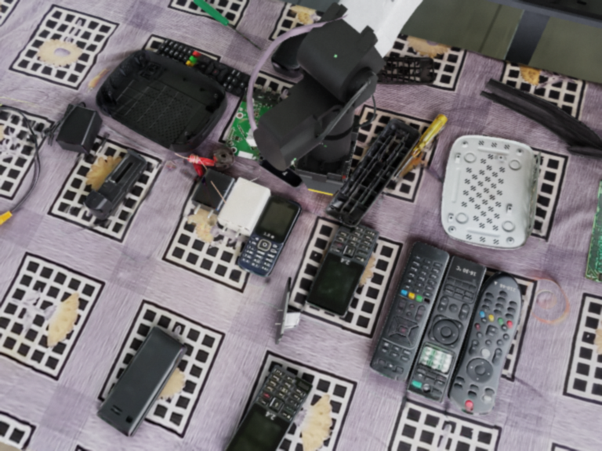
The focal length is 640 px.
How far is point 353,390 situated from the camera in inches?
32.07

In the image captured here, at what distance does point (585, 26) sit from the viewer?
187.5 centimetres

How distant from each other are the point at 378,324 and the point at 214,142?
1.197 ft

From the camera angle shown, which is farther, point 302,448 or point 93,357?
point 93,357

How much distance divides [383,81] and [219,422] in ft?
1.826

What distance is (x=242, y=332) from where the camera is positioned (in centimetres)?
85.2

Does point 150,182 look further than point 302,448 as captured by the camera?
Yes

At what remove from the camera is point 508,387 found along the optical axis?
0.804m

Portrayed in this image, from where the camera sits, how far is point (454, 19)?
190.7 centimetres

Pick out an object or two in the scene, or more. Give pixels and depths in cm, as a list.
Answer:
- black router housing shell (179, 92): 99.5 cm
- black open remote casing (342, 205): 89.9 cm
- dark remote (497, 324): 81.3 cm
- black feature phone (322, 294): 84.8 cm
- black slim phone (132, 397): 81.0 cm

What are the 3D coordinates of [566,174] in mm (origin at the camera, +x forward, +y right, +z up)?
(912, 377, 72)

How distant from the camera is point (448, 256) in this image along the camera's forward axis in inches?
33.67

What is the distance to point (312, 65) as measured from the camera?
2.222 ft

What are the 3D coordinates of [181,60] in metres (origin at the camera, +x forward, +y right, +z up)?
(1.017, -0.190, 0.262)

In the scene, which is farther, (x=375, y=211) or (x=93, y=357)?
(x=375, y=211)

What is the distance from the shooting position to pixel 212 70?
39.69 inches

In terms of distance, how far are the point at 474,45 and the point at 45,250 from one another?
4.632ft

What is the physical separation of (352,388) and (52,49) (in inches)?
28.01
